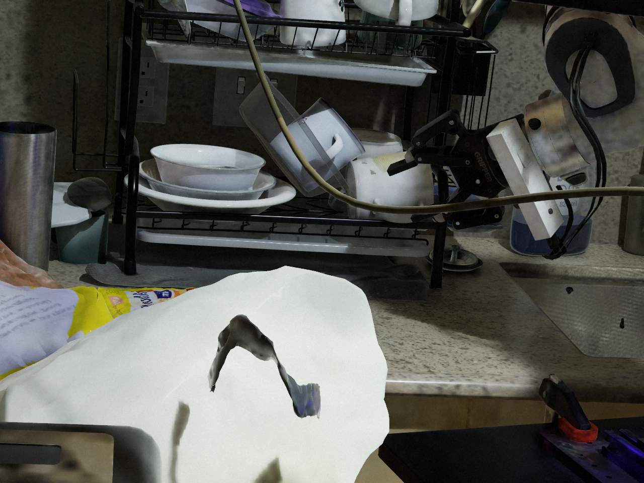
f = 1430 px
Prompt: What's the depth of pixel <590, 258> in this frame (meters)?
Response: Around 2.09 metres.

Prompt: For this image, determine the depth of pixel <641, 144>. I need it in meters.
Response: Around 1.56 metres.

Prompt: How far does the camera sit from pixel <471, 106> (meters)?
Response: Around 1.86 metres.

